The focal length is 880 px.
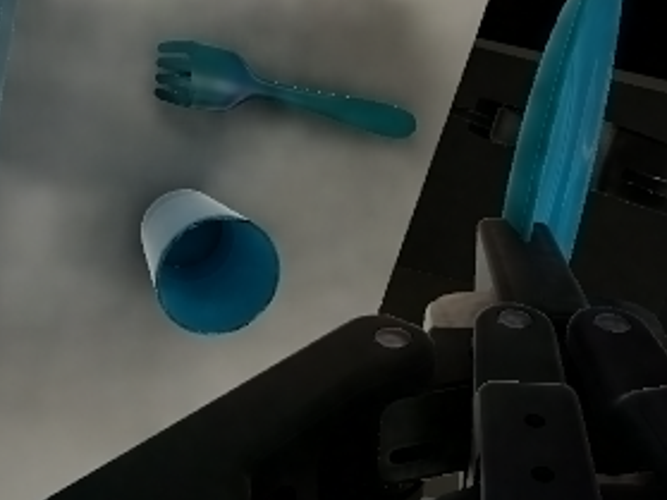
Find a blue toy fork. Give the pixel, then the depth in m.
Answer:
(206, 84), 0.314 m

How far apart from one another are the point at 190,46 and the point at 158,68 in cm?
1.4

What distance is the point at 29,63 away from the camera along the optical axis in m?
0.298

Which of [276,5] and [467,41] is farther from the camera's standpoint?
[467,41]

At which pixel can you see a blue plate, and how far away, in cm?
(577, 106), 22.8 cm

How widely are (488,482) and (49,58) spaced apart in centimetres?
25.4

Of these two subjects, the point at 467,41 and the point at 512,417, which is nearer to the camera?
the point at 512,417

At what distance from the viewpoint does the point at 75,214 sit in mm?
319

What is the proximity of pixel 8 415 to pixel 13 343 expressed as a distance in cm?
2.9

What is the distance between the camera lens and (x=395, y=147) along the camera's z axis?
0.359 meters

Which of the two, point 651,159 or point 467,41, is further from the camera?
point 467,41

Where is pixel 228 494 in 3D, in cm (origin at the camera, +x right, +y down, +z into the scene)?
(-1.1, 2.5, 9.2)

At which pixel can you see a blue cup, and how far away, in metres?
[209,278], 0.328 metres

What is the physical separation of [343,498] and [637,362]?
1.77 inches

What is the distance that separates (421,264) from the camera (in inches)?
36.88

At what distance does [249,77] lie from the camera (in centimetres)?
31.9

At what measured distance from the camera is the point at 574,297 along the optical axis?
0.137 m

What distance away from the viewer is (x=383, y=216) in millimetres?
368

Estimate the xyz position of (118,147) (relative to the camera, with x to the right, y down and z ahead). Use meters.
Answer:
(-0.076, -0.037, 0.317)

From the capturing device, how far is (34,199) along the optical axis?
31.3cm
